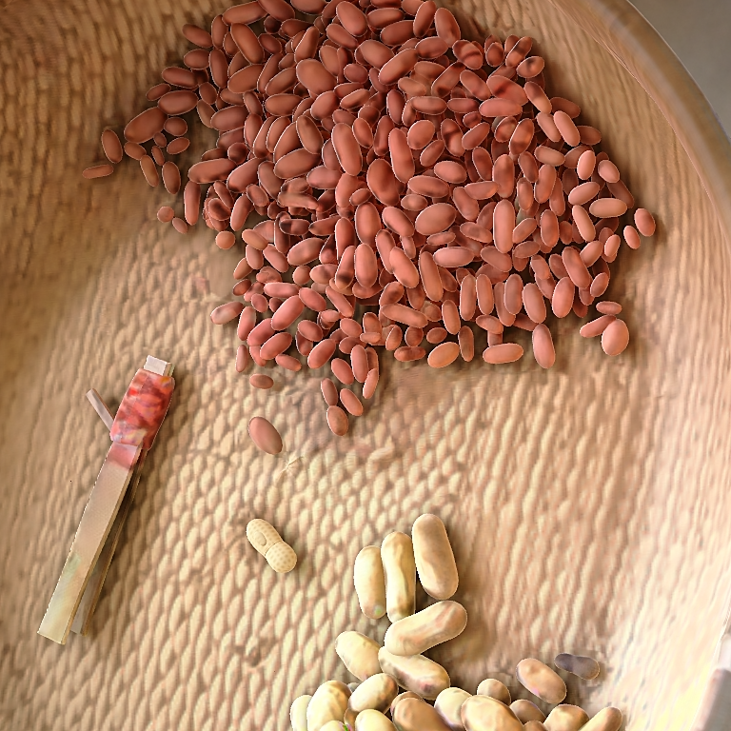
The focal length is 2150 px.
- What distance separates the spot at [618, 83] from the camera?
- 34.7 inches
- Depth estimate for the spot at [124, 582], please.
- 38.9 inches
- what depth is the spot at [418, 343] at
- 36.8 inches
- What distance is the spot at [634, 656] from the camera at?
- 35.0 inches
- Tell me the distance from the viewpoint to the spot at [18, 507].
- 40.0 inches
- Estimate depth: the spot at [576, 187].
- 35.7 inches
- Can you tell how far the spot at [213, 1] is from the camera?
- 38.6 inches
